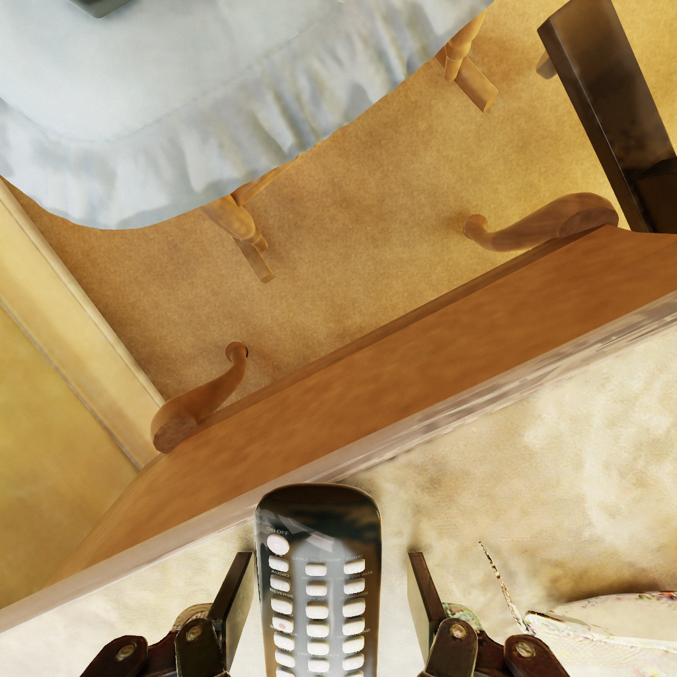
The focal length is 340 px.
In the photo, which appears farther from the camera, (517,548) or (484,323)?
(484,323)

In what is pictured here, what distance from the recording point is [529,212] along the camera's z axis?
65.9 centimetres

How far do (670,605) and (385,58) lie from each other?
304 millimetres

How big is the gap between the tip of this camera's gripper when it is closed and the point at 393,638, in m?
0.05

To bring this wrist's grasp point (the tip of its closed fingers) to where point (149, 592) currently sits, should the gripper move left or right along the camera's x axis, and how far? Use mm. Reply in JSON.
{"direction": "left", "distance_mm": 83}

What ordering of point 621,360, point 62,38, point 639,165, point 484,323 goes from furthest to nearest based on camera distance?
1. point 639,165
2. point 484,323
3. point 62,38
4. point 621,360

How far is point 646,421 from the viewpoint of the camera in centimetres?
13.7

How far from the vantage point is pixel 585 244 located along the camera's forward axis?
32.9 centimetres

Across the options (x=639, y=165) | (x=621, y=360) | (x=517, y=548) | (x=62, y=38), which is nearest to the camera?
(x=621, y=360)

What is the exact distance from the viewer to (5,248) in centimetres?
57.8

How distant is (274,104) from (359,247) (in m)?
0.48

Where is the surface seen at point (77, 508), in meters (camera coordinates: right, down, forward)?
(-0.377, 0.246, 0.497)

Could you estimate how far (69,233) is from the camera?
0.66 metres

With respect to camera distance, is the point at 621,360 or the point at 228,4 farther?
the point at 228,4

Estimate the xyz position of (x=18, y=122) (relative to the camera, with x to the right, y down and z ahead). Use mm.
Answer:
(-187, -127, 202)

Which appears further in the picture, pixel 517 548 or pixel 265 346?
pixel 265 346

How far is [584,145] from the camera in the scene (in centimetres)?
62.8

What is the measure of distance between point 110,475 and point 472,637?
638 mm

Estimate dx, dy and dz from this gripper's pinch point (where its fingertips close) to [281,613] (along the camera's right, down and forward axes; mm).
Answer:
(-19, 5, -24)

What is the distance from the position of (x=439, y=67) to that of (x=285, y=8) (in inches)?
21.20

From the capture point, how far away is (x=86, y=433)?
1.855 ft

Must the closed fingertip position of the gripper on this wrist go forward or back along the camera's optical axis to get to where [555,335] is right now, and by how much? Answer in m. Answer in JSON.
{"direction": "forward", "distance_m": 0.062}

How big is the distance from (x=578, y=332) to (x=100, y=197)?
0.31 m

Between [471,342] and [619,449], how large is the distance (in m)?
0.14

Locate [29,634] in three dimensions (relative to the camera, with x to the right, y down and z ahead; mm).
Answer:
(-148, 142, 165)

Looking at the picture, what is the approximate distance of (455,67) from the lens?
513 millimetres

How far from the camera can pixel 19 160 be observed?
212mm
